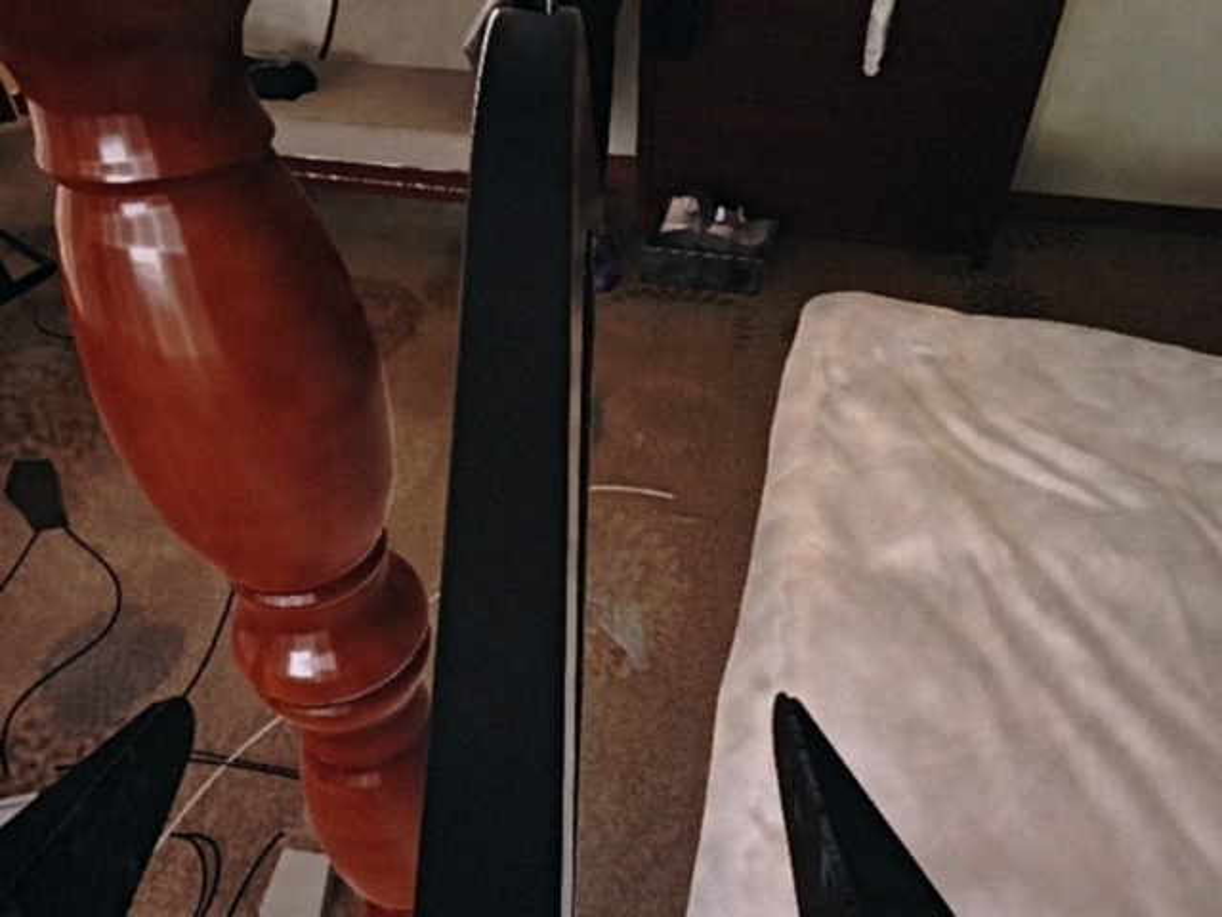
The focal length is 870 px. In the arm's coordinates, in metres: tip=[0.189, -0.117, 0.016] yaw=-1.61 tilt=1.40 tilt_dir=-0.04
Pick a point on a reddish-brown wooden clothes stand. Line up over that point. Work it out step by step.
Reddish-brown wooden clothes stand: at (159, 102)
Where the gripper would land: (499, 797)
Error right in the image: about -0.078 m
Error up in the image: about 0.129 m
Image right, in the arm's axes = (cos(yaw), sin(yaw)) = (cos(-1.61), sin(-1.61)) = (-0.039, -0.999)
Image up, in the arm's axes = (-sin(yaw), cos(yaw)) = (0.999, -0.039)
Move = error right * image right + error up * image up = -0.078 * (-0.039, -0.999) + 0.129 * (0.999, -0.039) = (0.132, 0.073) m
New position = tip + move = (0.189, -0.117) + (0.132, 0.073) = (0.321, -0.044) m
Length of the move = sqrt(0.132^2 + 0.073^2) = 0.151 m
Lined up to begin with (within 0.02 m)? 0.151 >= 0.02, so no
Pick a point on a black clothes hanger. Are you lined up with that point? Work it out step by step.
Black clothes hanger: at (541, 172)
Where the gripper would land: (499, 797)
Error right in the image: about 0.004 m
Error up in the image: about 0.055 m
Image right, in the arm's axes = (cos(yaw), sin(yaw)) = (cos(-1.61), sin(-1.61)) = (-0.039, -0.999)
Image up, in the arm's axes = (-sin(yaw), cos(yaw)) = (0.999, -0.039)
Move = error right * image right + error up * image up = 0.004 * (-0.039, -0.999) + 0.055 * (0.999, -0.039) = (0.055, -0.006) m
New position = tip + move = (0.189, -0.117) + (0.055, -0.006) = (0.244, -0.123) m
Length of the move = sqrt(0.055^2 + (-0.006)^2) = 0.055 m
Lined up (within 0.02 m)? 0.055 >= 0.02, so no
